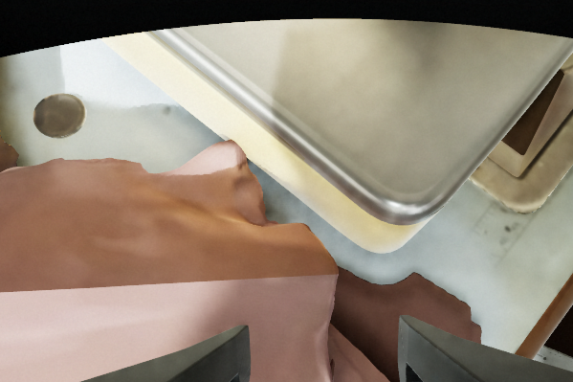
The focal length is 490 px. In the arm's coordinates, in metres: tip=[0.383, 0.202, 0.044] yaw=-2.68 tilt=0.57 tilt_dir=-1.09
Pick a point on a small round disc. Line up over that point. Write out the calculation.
Small round disc: at (64, 123)
Where the gripper would land: (329, 343)
Offset right in the image ~ -0.134 m
Offset up in the image ~ 0.106 m
Image right, in the arm's axes = (cos(yaw), sin(yaw)) = (cos(-2.68), sin(-2.68)) = (-0.895, -0.445)
Image up, in the arm's axes = (-sin(yaw), cos(yaw)) = (0.445, -0.895)
Move = offset right * image right + offset up * image up = -0.134 * (-0.895, -0.445) + 0.106 * (0.445, -0.895) = (0.167, -0.035) m
Goal = tip + move = (0.383, 0.202) + (0.167, -0.035) = (0.550, 0.167) m
Length of the move = sqrt(0.167**2 + (-0.035)**2) = 0.171 m
Already lined up (within 0.02 m)? 0.171 >= 0.02, so no
